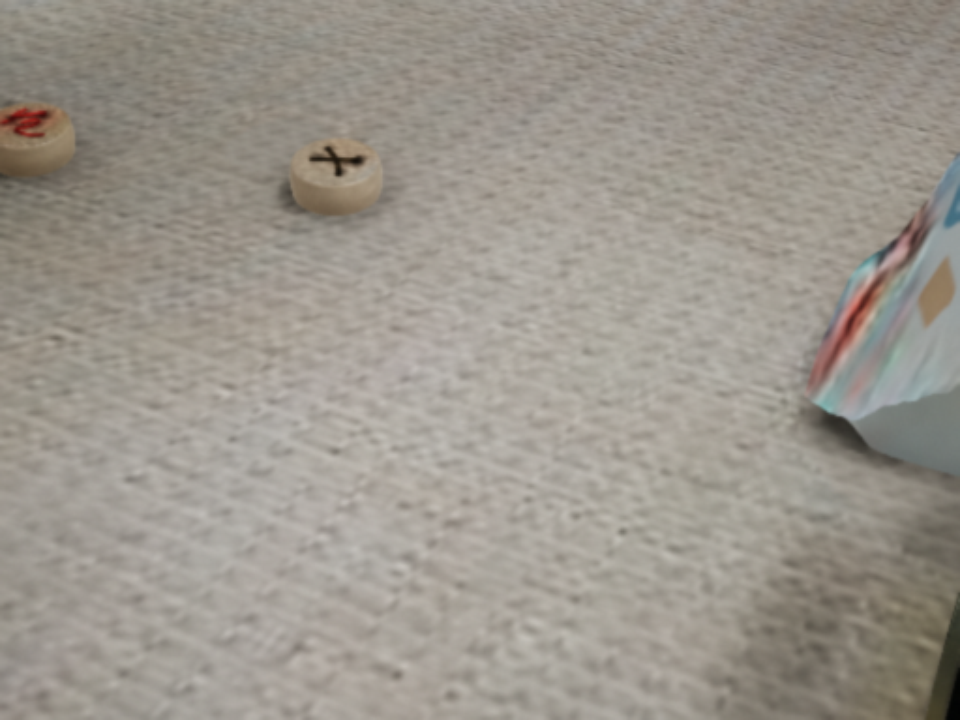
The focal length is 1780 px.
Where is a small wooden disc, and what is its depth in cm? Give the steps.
Pixel: (357, 186)
Opposite edges: (288, 177), (382, 177)
Size in the image = 382 - 288 = 94 px
Real size ≈ 2.5 cm
Distance from the camera = focal length · real size / size in the image = 1780 · 2.5 / 94 = 47.3 cm
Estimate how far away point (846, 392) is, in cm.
40.8
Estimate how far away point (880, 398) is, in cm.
40.1
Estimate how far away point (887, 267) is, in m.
0.429
